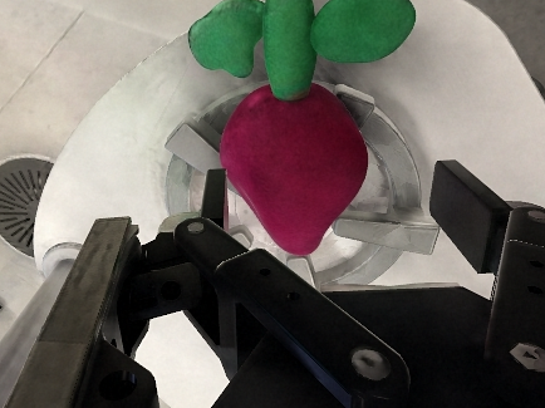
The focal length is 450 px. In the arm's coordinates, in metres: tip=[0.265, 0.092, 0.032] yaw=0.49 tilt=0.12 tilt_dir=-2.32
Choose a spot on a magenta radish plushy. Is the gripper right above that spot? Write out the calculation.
Magenta radish plushy: at (299, 126)
Spot straight below the gripper: (318, 142)
Gap right in the image ≈ -0.008 m
Gap up in the image ≈ 0.018 m
Image right, in the arm's axes = (cos(yaw), sin(yaw)) = (cos(0.49), sin(0.49)) = (0.882, 0.471)
Image up, in the arm's axes = (-sin(yaw), cos(yaw)) = (-0.471, 0.882)
Move = gap right × image right + gap up × image up = -0.008 × (0.882, 0.471) + 0.018 × (-0.471, 0.882) = (-0.016, 0.012) m
Goal = tip + move = (0.265, 0.092) + (-0.016, 0.012) = (0.249, 0.104) m
Distance to move = √((-0.016)² + 0.012²) = 0.02000 m
Lined up (within 0.02 m)? 0.02000 ≥ 0.02, so no
